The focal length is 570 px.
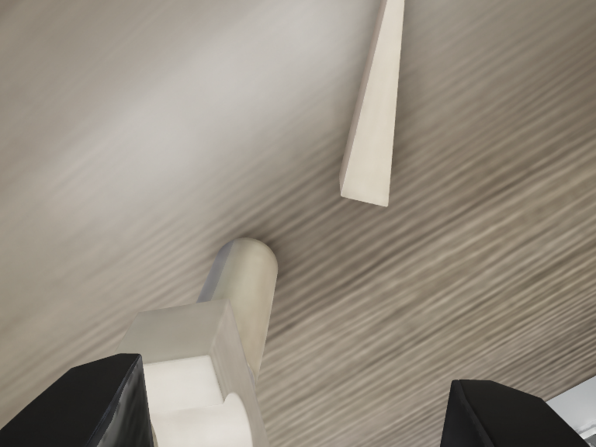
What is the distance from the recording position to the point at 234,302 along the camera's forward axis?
20.1 centimetres

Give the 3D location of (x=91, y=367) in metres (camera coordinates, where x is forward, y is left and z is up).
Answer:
(0.088, 0.032, -0.022)

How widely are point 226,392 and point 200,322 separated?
0.81 inches

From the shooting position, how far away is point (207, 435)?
0.547 ft

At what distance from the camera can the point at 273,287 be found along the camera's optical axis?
0.783ft

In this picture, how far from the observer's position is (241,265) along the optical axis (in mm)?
230

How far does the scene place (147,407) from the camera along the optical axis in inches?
3.83

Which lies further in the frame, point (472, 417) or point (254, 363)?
point (254, 363)

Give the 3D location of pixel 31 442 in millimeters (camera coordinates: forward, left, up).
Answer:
(71, 33, -27)

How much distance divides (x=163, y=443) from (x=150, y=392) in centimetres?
3.2

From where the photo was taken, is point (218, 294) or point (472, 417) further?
point (218, 294)

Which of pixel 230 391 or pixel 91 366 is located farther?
pixel 230 391

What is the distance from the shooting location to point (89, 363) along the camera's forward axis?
8.9 cm

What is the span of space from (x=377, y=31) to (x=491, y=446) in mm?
164

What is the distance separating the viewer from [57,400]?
0.079 metres

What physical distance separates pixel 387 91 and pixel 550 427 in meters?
0.146

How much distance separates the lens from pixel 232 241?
255mm
